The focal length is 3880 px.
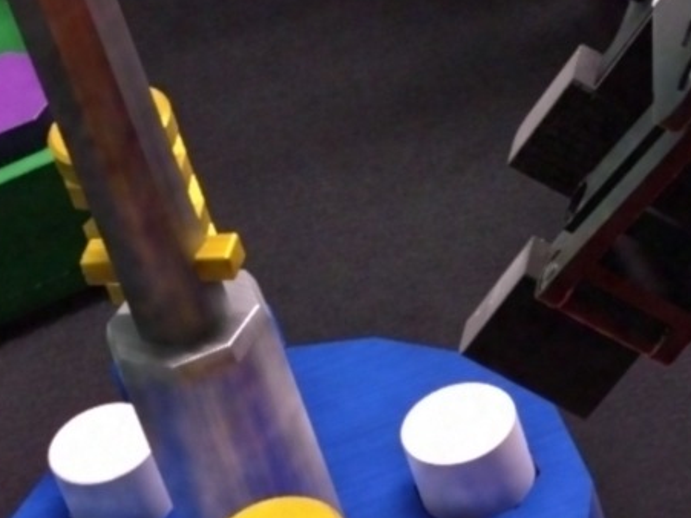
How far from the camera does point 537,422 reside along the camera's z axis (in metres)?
0.60

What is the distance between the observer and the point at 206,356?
1.829ft

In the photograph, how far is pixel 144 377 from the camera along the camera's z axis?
1.840ft

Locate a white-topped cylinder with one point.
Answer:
(468, 437)

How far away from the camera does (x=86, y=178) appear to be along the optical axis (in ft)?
1.78

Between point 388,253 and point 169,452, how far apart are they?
125 mm

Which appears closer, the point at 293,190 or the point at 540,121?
the point at 540,121

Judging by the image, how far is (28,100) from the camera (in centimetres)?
71.0

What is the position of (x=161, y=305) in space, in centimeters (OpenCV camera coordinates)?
(-2.6, 0.7, 55.5)

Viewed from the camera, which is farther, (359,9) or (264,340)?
(359,9)

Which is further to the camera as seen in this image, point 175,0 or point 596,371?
point 175,0

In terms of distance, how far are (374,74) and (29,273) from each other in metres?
0.08

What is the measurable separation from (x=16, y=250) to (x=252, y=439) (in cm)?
13.4

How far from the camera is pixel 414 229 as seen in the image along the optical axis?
2.264 ft

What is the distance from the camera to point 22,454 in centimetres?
67.1

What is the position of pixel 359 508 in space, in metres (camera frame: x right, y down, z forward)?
(0.002, 0.039, 0.601)

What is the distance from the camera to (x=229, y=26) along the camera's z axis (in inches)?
29.66

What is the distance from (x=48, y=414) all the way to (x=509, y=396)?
0.10 m
